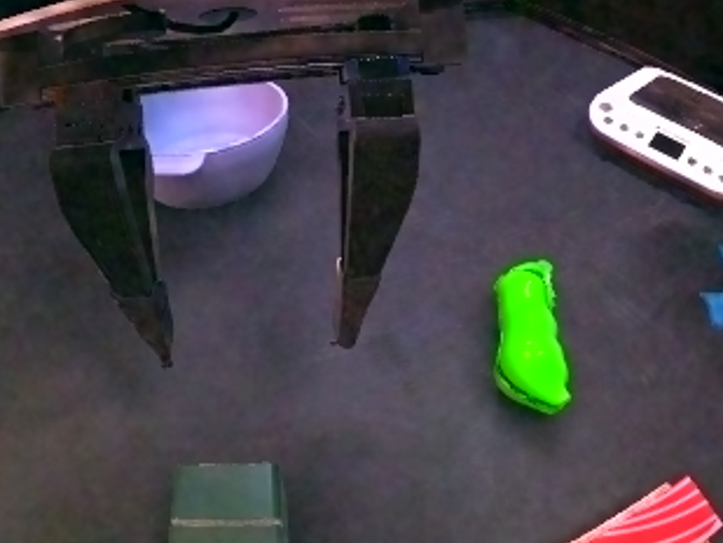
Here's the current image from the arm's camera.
camera-to-green block seen at <256, 504> distance: 6 inches
point <258, 363> camera range: 10 inches
nearer to lens (the white appliance seen at <684, 150> / point <586, 45>): the white appliance seen at <684, 150>
the green pea pod seen at <536, 359>/point <429, 129> closer to camera: the green pea pod seen at <536, 359>
farther target (point <216, 253>, point <567, 452>): point <216, 253>
point <438, 50> distance from lens: 6 inches
est. distance the green pea pod seen at <536, 359> to the white appliance seen at <684, 150>: 10 inches
point <492, 253> distance from the green block seen at <256, 504>: 8 inches
